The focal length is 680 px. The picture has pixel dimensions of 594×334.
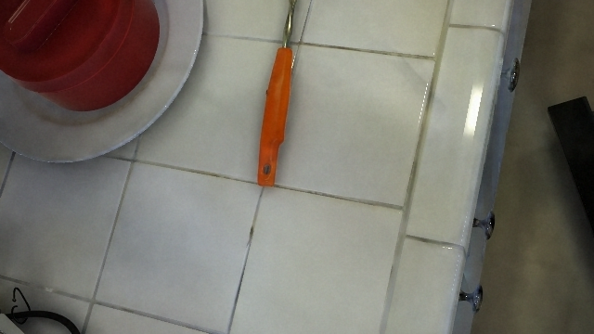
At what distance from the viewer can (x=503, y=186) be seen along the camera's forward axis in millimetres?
1352

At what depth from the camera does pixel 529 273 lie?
4.257 feet

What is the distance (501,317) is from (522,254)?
0.127m

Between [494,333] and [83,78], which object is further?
[494,333]

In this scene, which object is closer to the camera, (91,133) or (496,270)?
(91,133)

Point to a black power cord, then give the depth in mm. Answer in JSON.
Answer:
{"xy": [45, 314], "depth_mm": 511}

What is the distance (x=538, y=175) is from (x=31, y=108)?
3.434 ft

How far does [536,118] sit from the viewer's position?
1370mm

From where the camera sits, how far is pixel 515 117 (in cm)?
138.2

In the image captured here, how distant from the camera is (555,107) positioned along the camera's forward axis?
130.0cm

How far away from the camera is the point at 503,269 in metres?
1.312

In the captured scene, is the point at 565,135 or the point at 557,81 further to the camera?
the point at 557,81

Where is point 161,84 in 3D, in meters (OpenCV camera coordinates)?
(-0.104, -0.063, 0.521)

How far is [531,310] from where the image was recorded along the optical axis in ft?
4.198

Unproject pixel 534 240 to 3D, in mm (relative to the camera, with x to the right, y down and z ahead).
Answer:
(455, 142, 1311)

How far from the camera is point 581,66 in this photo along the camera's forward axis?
54.07 inches

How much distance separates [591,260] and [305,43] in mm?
968

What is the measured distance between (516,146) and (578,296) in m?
0.311
